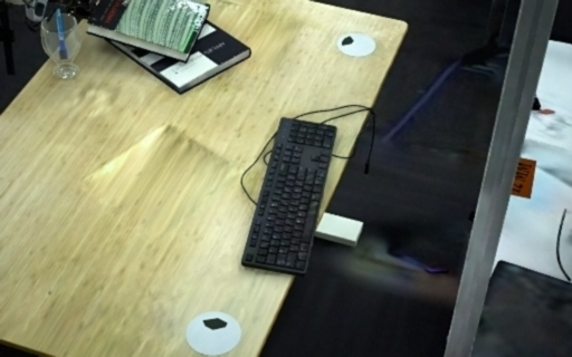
Of the pair point x=49, y=252 and the glass seen at x=64, y=57, the one farther out is the glass seen at x=64, y=57.
The black keyboard seen at x=306, y=152 lies at roughly 7.3 feet from the camera.
From the lens, point x=85, y=335 is about 6.2 feet away.
Relative to the camera, point x=43, y=223 sits at a depth of 6.9 feet.
From the camera's viewpoint, the farther of point x=197, y=15 and point x=131, y=324 is point x=197, y=15.
